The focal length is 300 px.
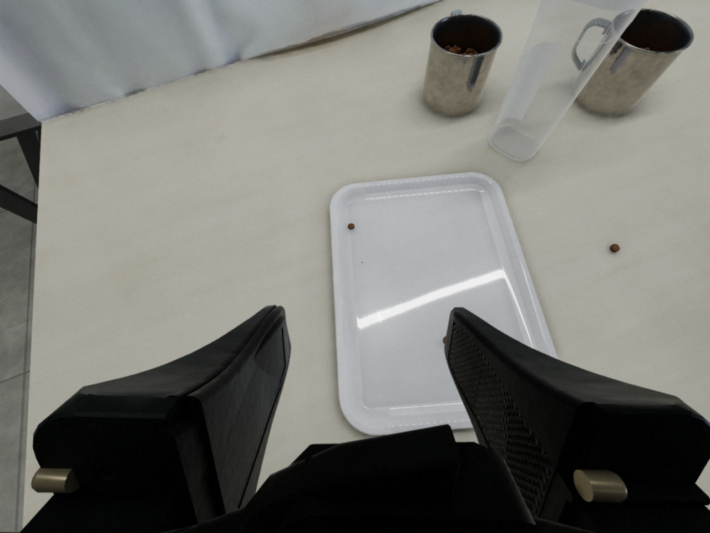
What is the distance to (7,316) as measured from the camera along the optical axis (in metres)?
1.14

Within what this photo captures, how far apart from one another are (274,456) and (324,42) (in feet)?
1.88

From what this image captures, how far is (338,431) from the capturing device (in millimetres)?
261

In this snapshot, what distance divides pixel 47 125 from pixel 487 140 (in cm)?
62.9

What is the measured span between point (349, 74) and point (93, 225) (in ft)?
1.31

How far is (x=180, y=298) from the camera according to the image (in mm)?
319

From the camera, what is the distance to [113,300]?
1.059 feet

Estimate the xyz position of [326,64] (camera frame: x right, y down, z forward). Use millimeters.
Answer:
(-43, -311, 459)

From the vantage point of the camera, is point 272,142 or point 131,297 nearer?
point 131,297

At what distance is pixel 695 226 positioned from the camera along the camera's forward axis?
1.042ft

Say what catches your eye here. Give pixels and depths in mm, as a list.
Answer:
- clear container (572, 36): 235 mm
- steel mug (453, 79): 356 mm

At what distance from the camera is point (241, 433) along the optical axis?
0.236ft

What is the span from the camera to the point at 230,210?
0.36 meters

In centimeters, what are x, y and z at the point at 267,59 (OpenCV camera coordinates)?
(-13.9, -32.9, 47.3)

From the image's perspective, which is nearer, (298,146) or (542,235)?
(542,235)

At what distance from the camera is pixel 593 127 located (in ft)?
1.24

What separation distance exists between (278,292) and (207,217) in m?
0.14

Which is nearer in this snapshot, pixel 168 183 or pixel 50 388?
pixel 50 388
